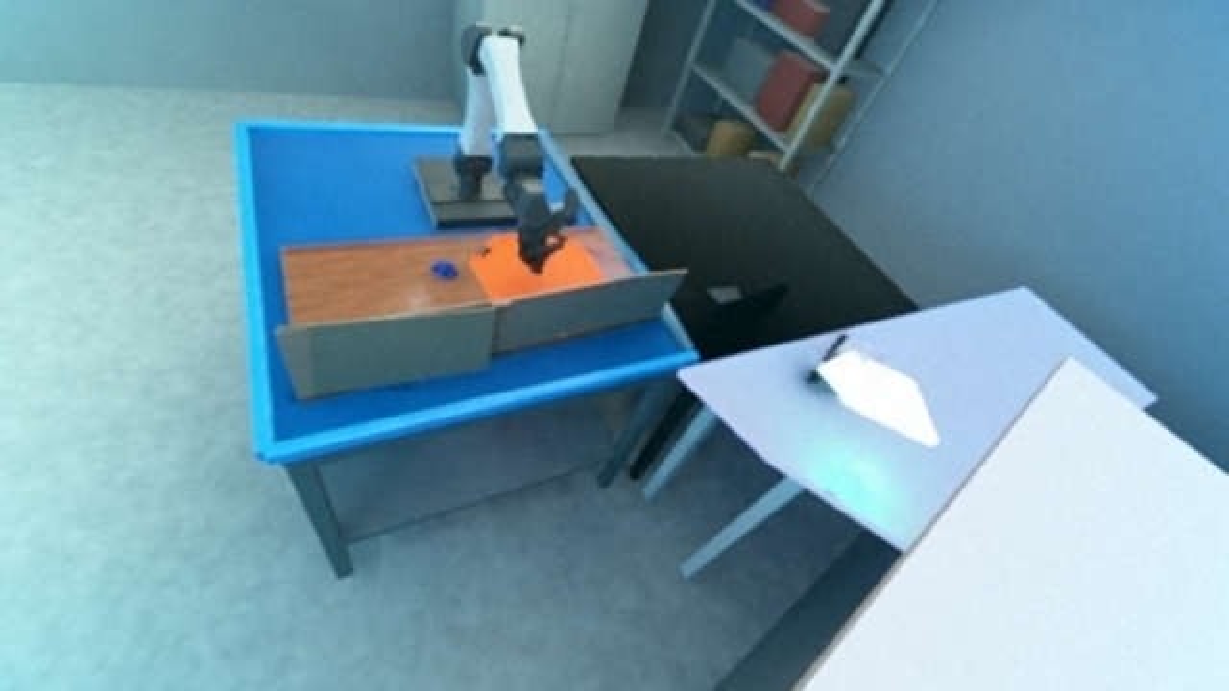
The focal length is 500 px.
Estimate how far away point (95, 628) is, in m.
1.137
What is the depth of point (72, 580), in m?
1.179
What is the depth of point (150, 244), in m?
1.825
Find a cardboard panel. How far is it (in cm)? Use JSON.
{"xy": [406, 354], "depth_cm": 85.6}
